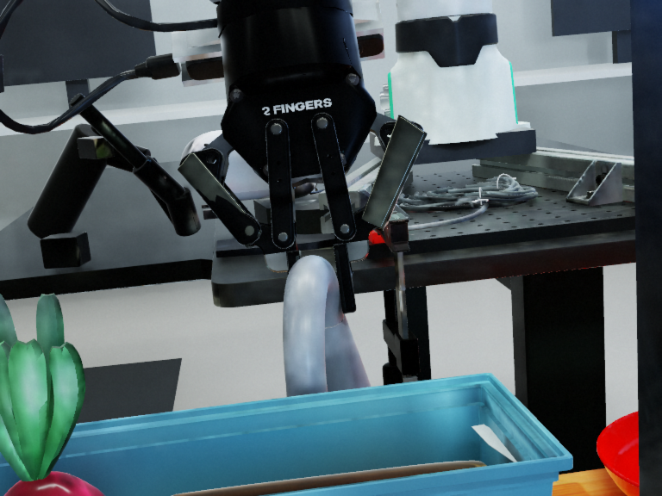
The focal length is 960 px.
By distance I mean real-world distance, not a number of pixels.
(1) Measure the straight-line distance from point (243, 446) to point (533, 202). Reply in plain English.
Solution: About 65.2 cm.
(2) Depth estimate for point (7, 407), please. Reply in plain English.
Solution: Point (7, 407) sits about 34.5 cm away.
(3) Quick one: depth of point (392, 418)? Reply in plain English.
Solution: The camera is 42.6 cm from point (392, 418).
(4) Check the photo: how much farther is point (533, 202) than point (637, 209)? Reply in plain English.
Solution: It's 55.5 cm deeper.
